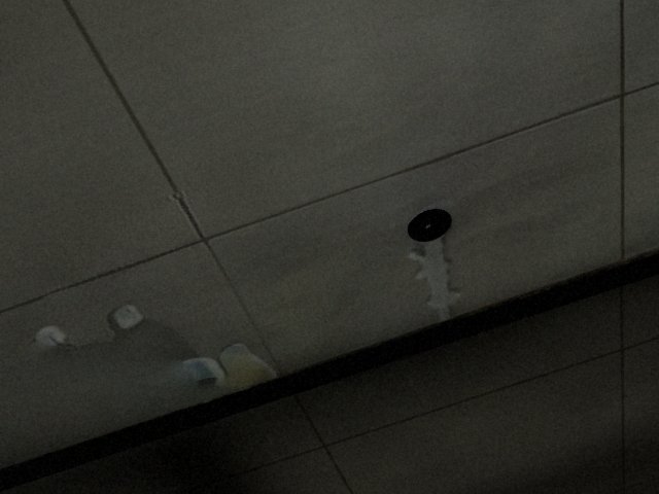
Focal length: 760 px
<question>Could you tell me how far apart the spot at (412, 225) and the spot at (432, 222) really are?</question>
<answer>1 in</answer>
<question>Could you tell me how far apart the spot at (424, 226) and the spot at (421, 214) really are?</question>
<answer>1 in</answer>
<question>The spot at (443, 217) is how far from the camera?</question>
<answer>38 in</answer>
<question>How far does the spot at (432, 222) lie from the point of view of this shot?</question>
<answer>38 in</answer>
<question>Is the spot at (425, 233) more distant from the camera than 90 in? True or false?</question>
<answer>false</answer>
<question>If I'm looking through this camera, how far away is the spot at (421, 214)?</question>
<answer>38 in</answer>
<question>In this image, is the spot at (424, 226) over 91 in away from the camera? True or false?</question>
<answer>false</answer>
